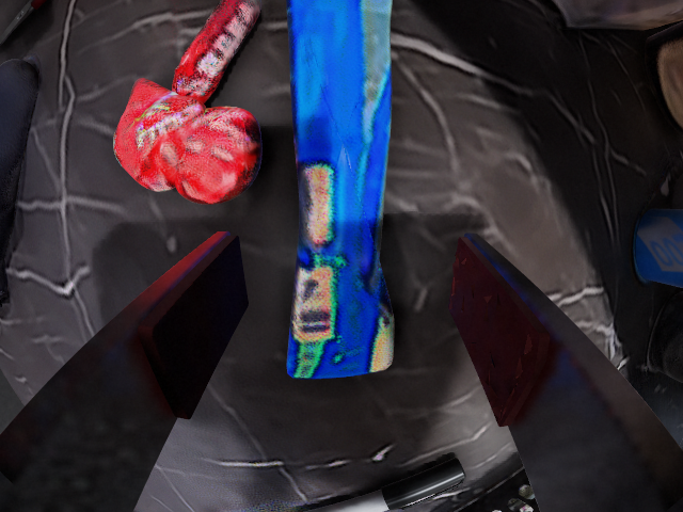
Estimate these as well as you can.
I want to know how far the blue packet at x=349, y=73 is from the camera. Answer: approximately 96 mm
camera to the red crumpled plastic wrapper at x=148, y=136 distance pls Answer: approximately 94 mm
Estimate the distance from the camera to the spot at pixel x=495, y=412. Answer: approximately 48 mm
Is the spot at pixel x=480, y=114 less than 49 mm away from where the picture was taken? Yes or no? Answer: no
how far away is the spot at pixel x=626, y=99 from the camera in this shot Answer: approximately 122 mm
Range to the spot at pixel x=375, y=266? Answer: approximately 107 mm
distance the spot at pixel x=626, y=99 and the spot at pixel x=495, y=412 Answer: approximately 208 mm
